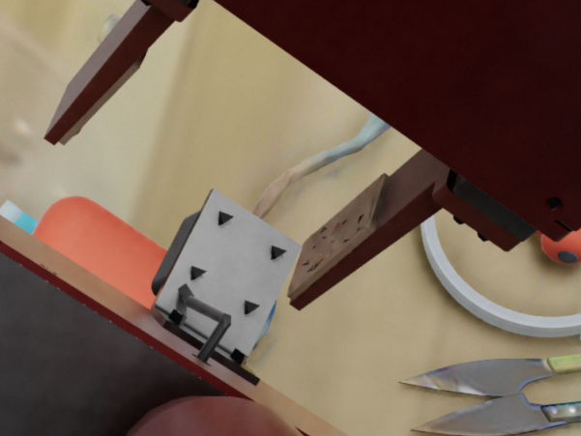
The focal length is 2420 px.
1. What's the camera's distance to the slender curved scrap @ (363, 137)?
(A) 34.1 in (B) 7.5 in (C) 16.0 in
(A) 34.1 in
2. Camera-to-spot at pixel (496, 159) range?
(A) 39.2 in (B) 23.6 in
(B) 23.6 in
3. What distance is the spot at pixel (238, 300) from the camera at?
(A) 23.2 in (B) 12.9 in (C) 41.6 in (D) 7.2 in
(A) 23.2 in
